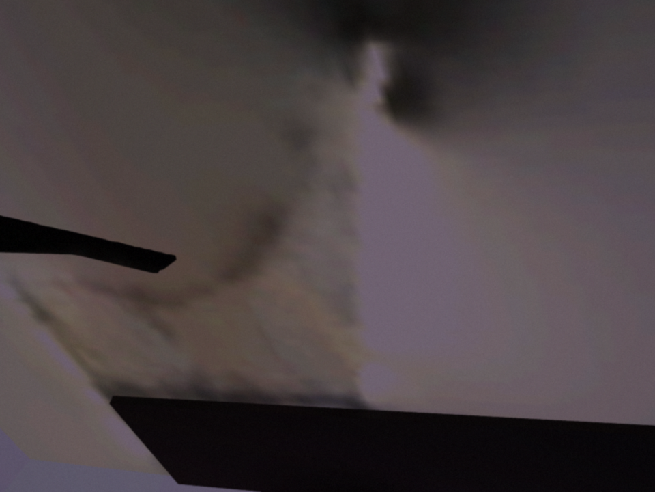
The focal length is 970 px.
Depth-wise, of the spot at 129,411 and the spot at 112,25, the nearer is the spot at 112,25.
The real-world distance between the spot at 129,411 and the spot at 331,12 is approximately 9.7 inches.
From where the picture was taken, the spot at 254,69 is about 10.1 inches away.
